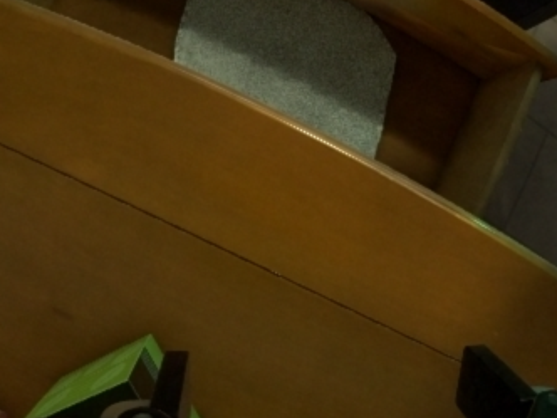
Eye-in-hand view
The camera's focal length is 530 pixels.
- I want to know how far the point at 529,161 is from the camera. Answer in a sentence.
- Along the camera's viewing axis, the point at 529,161 is 124.0 cm out.
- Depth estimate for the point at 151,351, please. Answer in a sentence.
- The camera's distance to the point at 151,351 comes out to 28.3 cm.
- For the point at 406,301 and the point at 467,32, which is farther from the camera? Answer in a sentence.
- Of the point at 406,301 and the point at 467,32, the more remote from the camera is the point at 467,32.
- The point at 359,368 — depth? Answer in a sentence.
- The distance between the lens and the point at 359,368 is 31.6 cm.
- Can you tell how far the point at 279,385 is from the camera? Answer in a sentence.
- Seen from the camera, the point at 279,385 lies at a depth of 31.2 cm.
